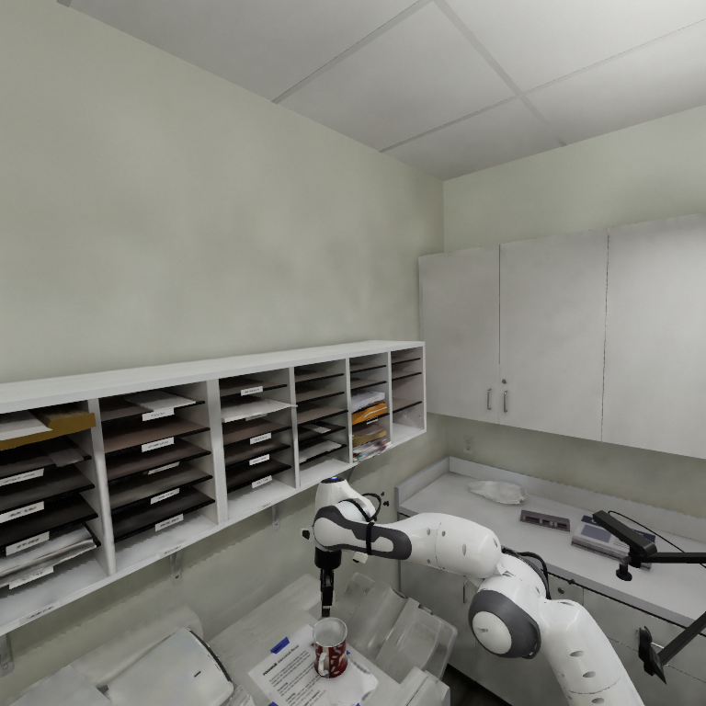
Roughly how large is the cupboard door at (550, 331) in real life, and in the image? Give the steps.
True span ~ 90.8 cm
Opposite edges: (547, 432), (554, 235)
Apparent span = sqrt((554 - 547)**2 + (432 - 235)**2) = 197 px
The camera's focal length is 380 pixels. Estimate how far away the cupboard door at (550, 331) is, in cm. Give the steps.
Depth = focal length * true span / apparent span = 380 * 90.8 / 197 = 175.1 cm
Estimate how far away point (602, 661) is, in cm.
61.0
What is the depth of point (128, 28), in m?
1.029
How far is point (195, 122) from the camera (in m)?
1.196
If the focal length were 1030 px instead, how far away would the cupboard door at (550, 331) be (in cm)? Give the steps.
Depth = focal length * true span / apparent span = 1030 * 90.8 / 197 = 474.7 cm
